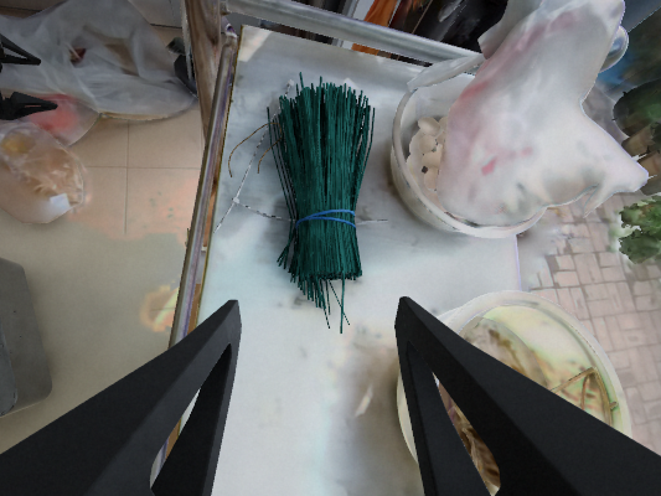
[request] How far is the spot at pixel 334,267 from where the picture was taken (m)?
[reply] around 0.194 m
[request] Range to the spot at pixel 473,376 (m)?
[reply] around 0.066 m
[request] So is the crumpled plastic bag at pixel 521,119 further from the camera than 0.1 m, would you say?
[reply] yes
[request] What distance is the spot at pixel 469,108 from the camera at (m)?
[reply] around 0.196 m
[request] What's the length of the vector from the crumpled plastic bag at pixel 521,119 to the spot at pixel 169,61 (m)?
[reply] around 1.701 m
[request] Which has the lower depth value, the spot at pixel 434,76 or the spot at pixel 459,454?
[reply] the spot at pixel 459,454
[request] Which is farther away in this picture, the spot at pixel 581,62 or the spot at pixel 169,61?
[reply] the spot at pixel 169,61
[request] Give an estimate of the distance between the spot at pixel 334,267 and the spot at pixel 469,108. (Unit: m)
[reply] around 0.122 m
